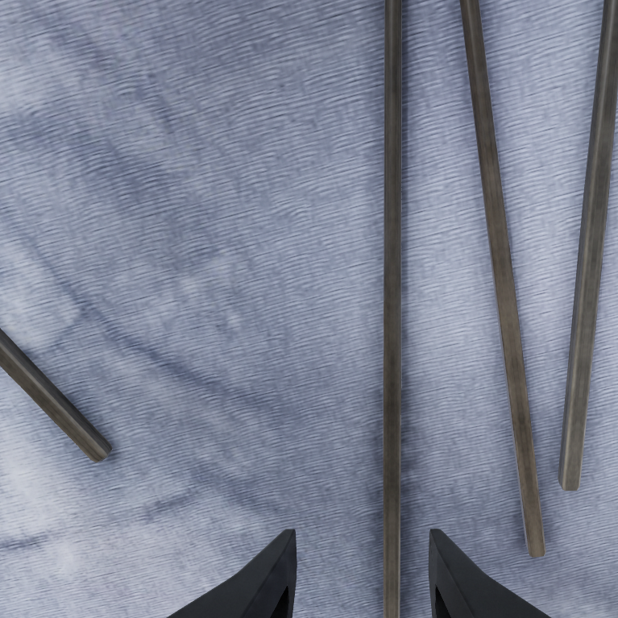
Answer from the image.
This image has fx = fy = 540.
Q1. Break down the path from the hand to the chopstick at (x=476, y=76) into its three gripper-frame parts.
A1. 3.1 cm right / 12.4 cm up / 3.6 cm forward

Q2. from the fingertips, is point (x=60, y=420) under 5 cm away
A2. nope

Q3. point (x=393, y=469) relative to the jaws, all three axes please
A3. 1.0 cm right / 0.1 cm up / 3.8 cm forward

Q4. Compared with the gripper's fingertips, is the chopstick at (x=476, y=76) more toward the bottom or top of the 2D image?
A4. top

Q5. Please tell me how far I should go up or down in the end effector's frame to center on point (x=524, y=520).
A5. 2.0 cm down

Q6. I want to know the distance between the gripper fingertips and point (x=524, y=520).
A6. 7.1 cm

